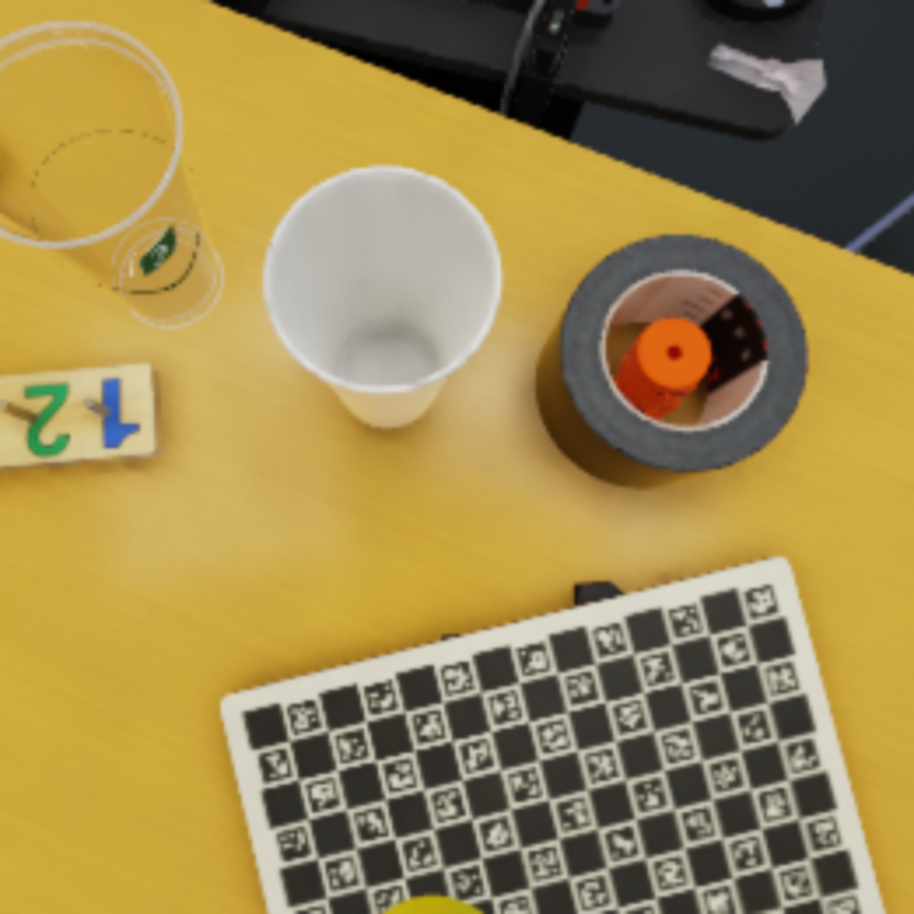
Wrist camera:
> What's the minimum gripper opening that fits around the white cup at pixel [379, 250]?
0.090 m
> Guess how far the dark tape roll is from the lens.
About 0.274 m from the camera.
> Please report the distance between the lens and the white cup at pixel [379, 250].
Estimated at 0.245 m.
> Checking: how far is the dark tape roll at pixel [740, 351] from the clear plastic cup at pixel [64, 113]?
approx 0.338 m
